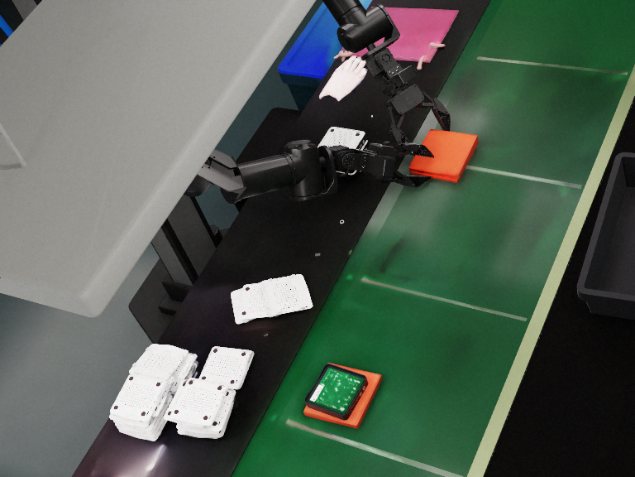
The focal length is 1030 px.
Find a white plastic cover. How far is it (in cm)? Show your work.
Location: (294, 281)
Endpoints: (264, 298), (308, 290)
Span in the image = √((308 - 264)² + (298 - 290)²) = 45 px
Physical span ≈ 10.2 cm
Depth = focal length × physical span / span in the image = 1030 × 10.2 / 45 = 233.5 cm
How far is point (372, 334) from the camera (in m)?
2.244
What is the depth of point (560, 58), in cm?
267.1
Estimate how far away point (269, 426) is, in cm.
215.8
